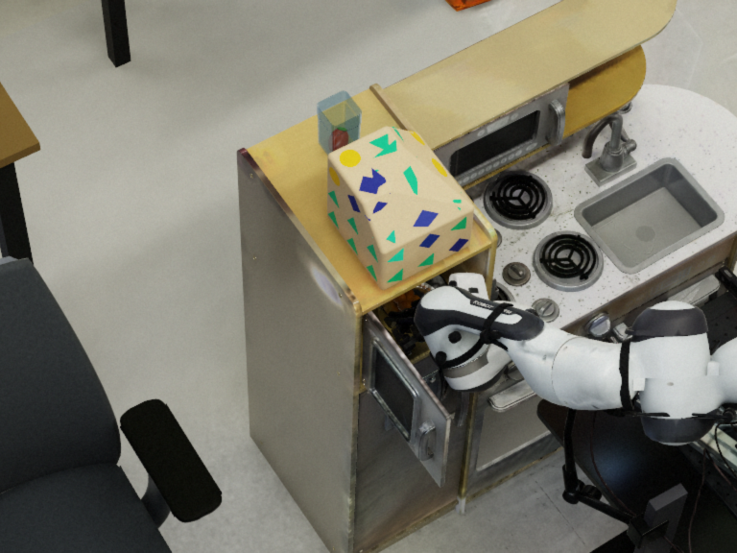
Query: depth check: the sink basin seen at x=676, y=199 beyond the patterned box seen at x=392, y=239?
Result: Yep.
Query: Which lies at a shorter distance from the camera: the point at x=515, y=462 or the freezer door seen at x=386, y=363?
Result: The freezer door seen at x=386, y=363.
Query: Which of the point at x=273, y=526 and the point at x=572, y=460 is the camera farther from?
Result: The point at x=273, y=526.
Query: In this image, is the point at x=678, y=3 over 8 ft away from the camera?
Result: Yep.
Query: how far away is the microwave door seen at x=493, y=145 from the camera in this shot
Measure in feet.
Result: About 12.9 ft.
